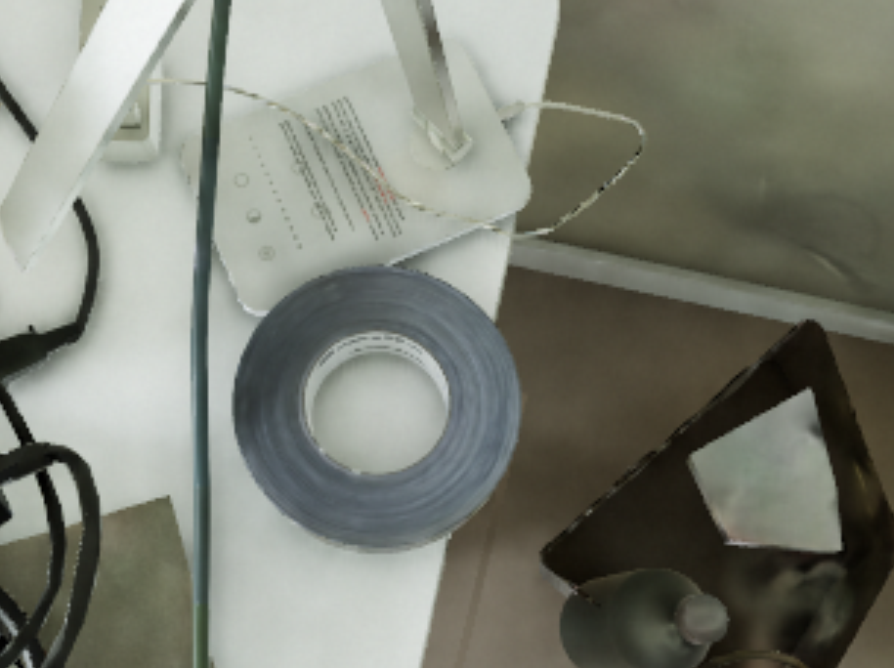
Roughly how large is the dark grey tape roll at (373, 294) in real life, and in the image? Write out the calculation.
Real span ≈ 15.5 cm
Edges: (231, 410), (521, 410)
Apparent span = 521 - 231 = 290 px
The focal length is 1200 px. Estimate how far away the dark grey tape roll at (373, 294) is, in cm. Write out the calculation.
Depth = focal length * real span / apparent span = 1200 * 15.5 / 290 = 64.1 cm
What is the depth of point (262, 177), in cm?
71.2
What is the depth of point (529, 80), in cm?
74.8
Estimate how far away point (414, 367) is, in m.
0.700
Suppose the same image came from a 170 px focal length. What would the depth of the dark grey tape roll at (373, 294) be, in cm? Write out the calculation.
Depth = focal length * real span / apparent span = 170 * 15.5 / 290 = 9.1 cm
